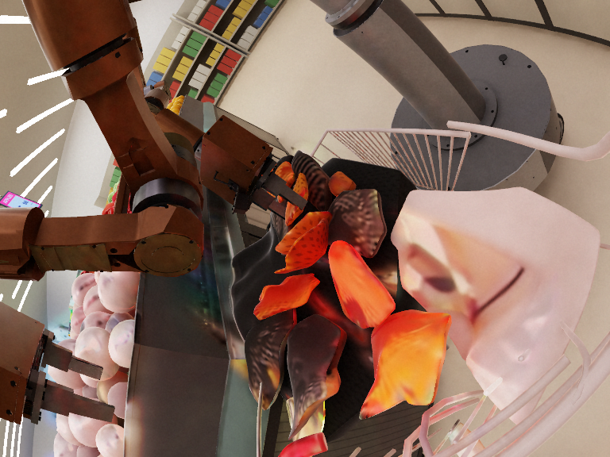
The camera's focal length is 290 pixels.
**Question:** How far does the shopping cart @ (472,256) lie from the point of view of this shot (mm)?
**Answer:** Looks like 299mm.

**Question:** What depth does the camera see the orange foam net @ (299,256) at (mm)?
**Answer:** 379mm.

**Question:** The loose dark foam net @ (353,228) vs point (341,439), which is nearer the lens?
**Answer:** The closer one is the loose dark foam net @ (353,228).

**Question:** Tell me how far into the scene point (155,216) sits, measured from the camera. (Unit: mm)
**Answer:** Approximately 201mm.

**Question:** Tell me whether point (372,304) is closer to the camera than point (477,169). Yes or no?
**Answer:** Yes

